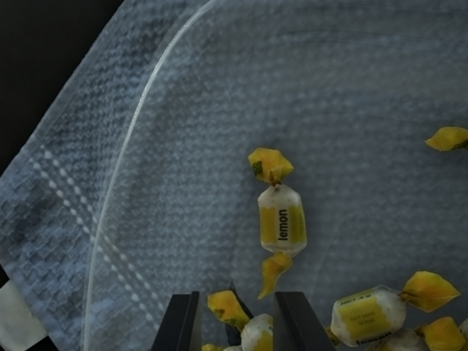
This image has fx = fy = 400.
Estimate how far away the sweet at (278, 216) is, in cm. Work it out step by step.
Actual size ≈ 4.2 cm
Endpoints: (274, 150), (282, 272)
Apparent size = √((282 − 274)² + (272 − 150)²) = 122 px
Depth = focal length × actual size / apparent size = 400 × 4.2 / 122 = 13.8 cm
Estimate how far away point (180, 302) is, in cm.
9.0
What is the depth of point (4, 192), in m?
0.193
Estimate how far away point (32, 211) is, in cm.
19.1
